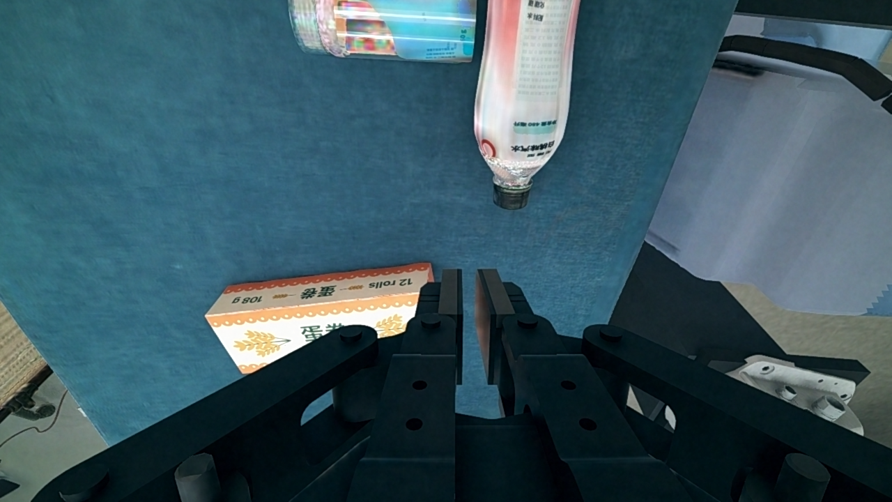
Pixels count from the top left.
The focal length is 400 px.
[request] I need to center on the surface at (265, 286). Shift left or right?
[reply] left
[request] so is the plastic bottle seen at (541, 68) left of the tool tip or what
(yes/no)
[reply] no
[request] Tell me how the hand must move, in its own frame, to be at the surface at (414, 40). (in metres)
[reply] left by 0.028 metres, up by 0.108 metres and forward by 0.160 metres
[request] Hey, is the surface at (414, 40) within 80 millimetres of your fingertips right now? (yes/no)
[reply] no
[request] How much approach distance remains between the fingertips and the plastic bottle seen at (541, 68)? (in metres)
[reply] 0.151 metres
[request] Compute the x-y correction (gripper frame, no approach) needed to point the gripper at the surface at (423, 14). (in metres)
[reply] left by 0.022 metres and up by 0.121 metres
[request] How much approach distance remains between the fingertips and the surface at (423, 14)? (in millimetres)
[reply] 154 millimetres
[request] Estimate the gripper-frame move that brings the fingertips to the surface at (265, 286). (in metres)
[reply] left by 0.198 metres, down by 0.107 metres and forward by 0.261 metres
